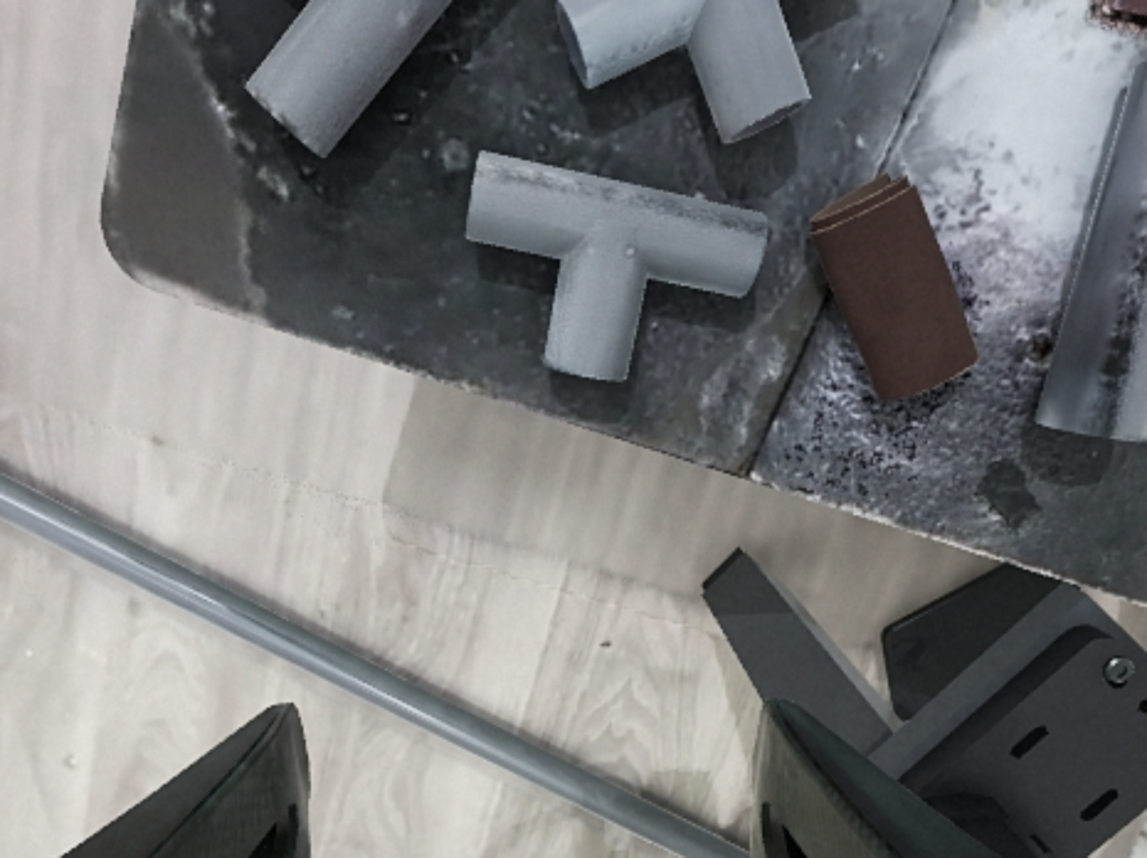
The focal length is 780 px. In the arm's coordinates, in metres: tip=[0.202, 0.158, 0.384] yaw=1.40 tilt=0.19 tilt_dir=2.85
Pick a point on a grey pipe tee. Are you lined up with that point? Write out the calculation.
Grey pipe tee: pixel (640, 223)
Where the gripper would land: (515, 363)
Offset right in the image ≈ 0.037 m
Offset up in the image ≈ 0.070 m
Image right, in the arm's axes = (cos(yaw), sin(yaw)) = (cos(1.40), sin(1.40)) = (0.170, 0.985)
Image up, in the arm's axes = (-sin(yaw), cos(yaw)) = (-0.985, 0.170)
Move = offset right × image right + offset up × image up = 0.037 × (0.170, 0.985) + 0.070 × (-0.985, 0.170) = (-0.063, 0.048) m
Goal = tip + move = (0.202, 0.158) + (-0.063, 0.048) = (0.139, 0.206) m
Distance to move = √((-0.063)² + 0.048²) = 0.079 m
Lined up (within 0.02 m)? 0.079 ≥ 0.02, so no
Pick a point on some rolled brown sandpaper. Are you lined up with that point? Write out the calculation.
Rolled brown sandpaper: pixel (899, 255)
Where the gripper would land: (515, 363)
Offset right in the image ≈ 0.114 m
Offset up in the image ≈ 0.060 m
Image right, in the arm's axes = (cos(yaw), sin(yaw)) = (cos(1.40), sin(1.40)) = (0.170, 0.985)
Image up, in the arm's axes = (-sin(yaw), cos(yaw)) = (-0.985, 0.170)
Move = offset right × image right + offset up × image up = 0.114 × (0.170, 0.985) + 0.060 × (-0.985, 0.170) = (-0.040, 0.122) m
Goal = tip + move = (0.202, 0.158) + (-0.040, 0.122) = (0.162, 0.280) m
Distance to move = √((-0.040)² + 0.122²) = 0.128 m
Lined up (within 0.02 m)? 0.128 ≥ 0.02, so no
